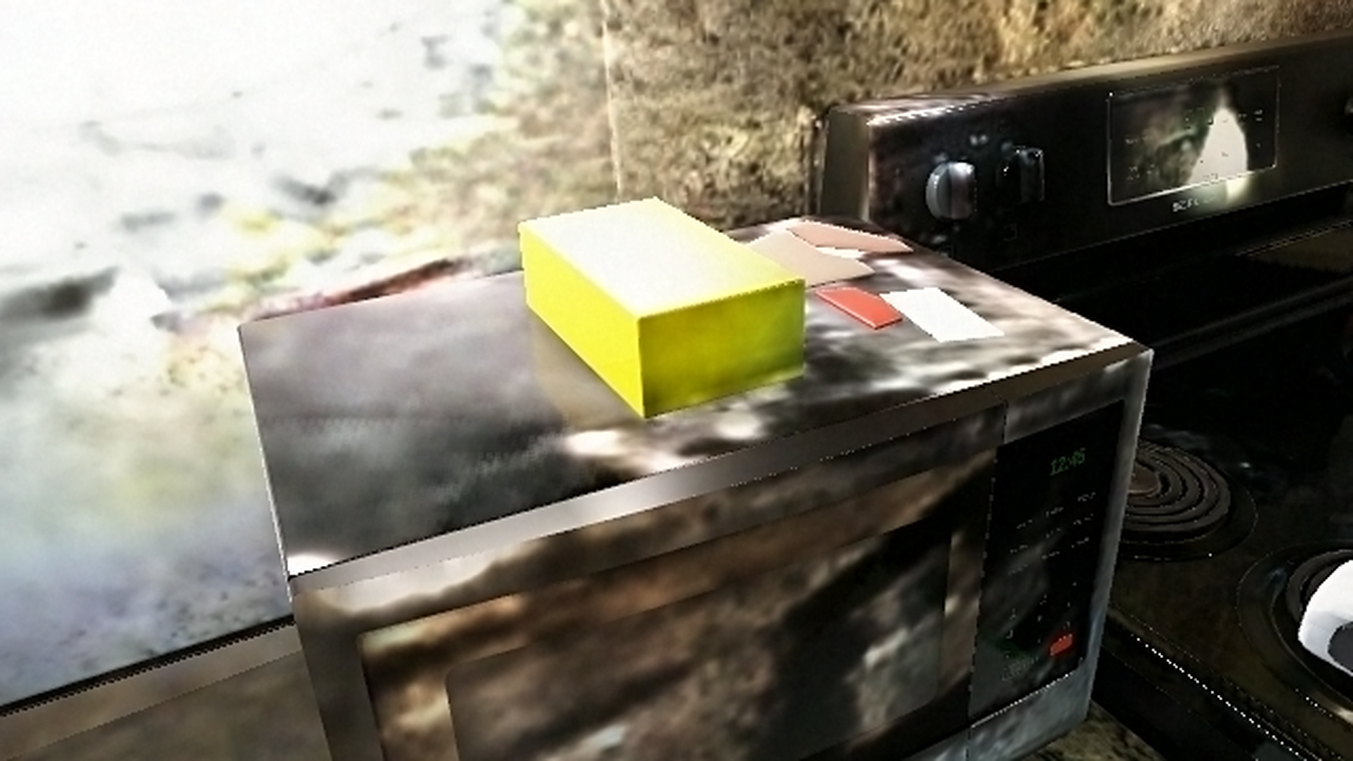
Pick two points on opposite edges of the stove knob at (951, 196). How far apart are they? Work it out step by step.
Actual span ≈ 4.5 cm
Opposite edges: (951, 163), (951, 219)
Span in the image = 219 - 163 = 56 px
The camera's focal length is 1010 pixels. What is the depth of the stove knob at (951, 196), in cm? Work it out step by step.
Depth = focal length * actual span / span in the image = 1010 * 4.5 / 56 = 81.2 cm
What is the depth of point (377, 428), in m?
0.493
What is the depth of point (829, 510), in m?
0.468
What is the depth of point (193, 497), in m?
0.747
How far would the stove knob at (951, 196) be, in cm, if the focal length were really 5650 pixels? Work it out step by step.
Depth = focal length * actual span / span in the image = 5650 * 4.5 / 56 = 454.0 cm
